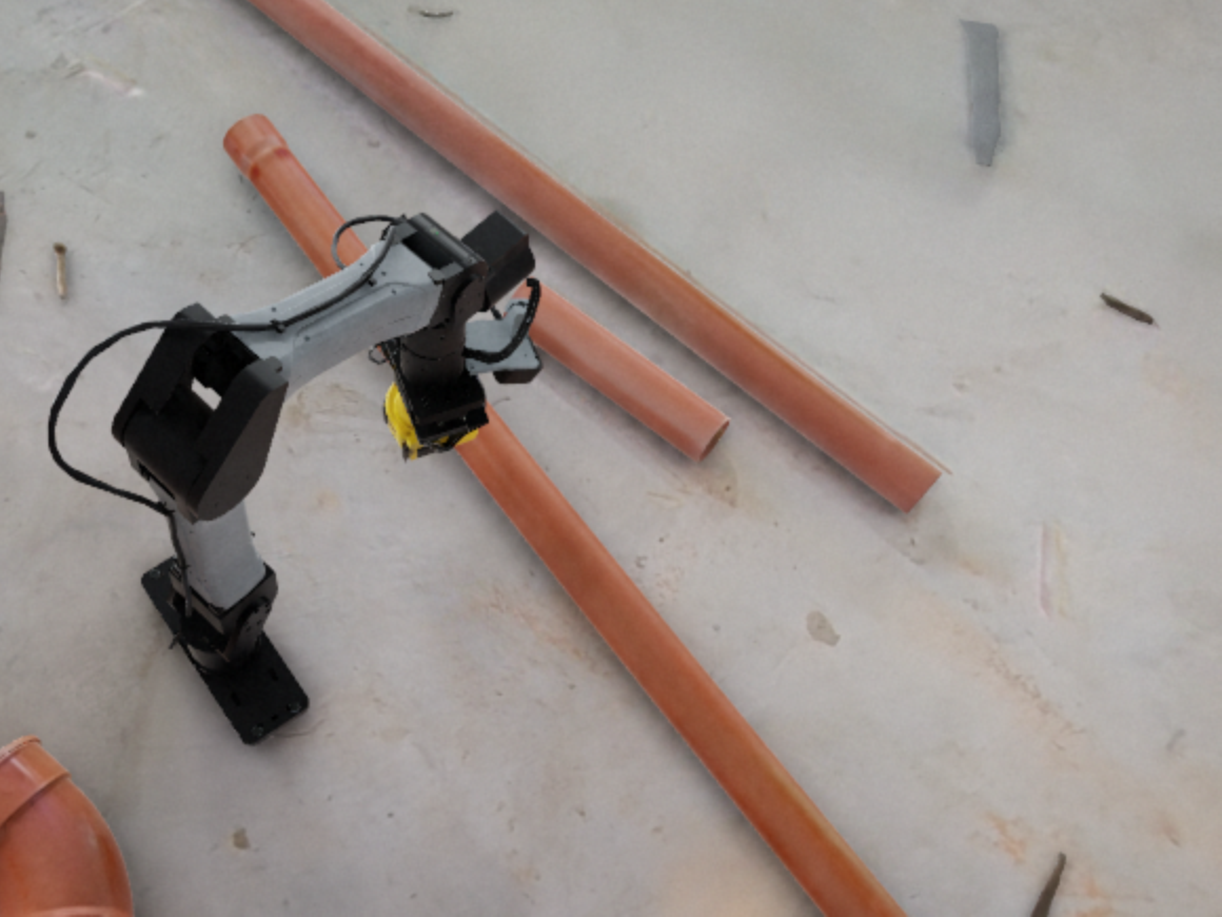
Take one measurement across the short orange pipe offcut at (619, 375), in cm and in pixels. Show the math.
Actual size ≈ 5.6 cm
Edge pixels: (605, 395), (636, 352)
Size in pixels = sqrt((636 - 605)^2 + (395 - 352)^2) = 53 px
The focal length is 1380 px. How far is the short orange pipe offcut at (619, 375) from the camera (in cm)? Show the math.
Depth = focal length * actual size / size in pixels = 1380 * 5.6 / 53 = 145.8 cm
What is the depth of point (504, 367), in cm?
124.5
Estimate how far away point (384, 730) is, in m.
1.30
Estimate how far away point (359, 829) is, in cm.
125.3
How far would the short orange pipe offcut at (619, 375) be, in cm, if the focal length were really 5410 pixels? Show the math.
Depth = focal length * actual size / size in pixels = 5410 * 5.6 / 53 = 571.6 cm
